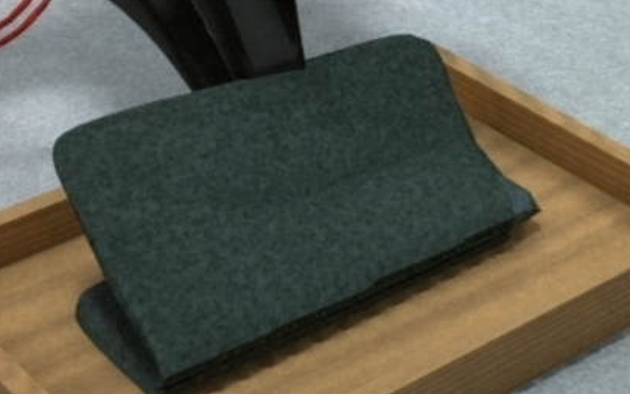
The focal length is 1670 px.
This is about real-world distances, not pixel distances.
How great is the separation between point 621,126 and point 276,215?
19.0 centimetres

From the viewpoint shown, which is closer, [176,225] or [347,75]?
[176,225]

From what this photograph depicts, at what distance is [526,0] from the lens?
76.4cm

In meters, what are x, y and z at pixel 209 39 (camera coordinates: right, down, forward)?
(-0.037, -0.054, 0.583)

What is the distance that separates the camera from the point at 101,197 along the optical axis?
20.17 inches

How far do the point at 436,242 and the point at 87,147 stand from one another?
0.389 ft

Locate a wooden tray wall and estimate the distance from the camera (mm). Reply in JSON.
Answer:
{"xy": [537, 119], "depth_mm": 622}

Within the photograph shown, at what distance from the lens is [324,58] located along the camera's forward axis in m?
0.57

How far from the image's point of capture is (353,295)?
534 millimetres

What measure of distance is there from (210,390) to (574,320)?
117 mm

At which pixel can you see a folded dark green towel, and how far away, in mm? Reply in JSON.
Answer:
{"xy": [346, 200], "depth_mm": 549}

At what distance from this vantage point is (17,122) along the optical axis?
2.227 feet

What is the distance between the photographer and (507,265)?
0.57 m

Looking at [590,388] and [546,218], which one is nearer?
[590,388]

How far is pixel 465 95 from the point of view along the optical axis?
653 millimetres

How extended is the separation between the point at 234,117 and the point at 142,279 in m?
0.07

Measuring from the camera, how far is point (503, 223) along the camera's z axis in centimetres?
56.7

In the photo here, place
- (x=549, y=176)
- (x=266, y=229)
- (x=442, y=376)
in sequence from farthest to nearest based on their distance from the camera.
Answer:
(x=549, y=176) > (x=266, y=229) > (x=442, y=376)

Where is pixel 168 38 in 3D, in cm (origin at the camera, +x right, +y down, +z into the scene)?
(-5.0, -5.4, 57.7)
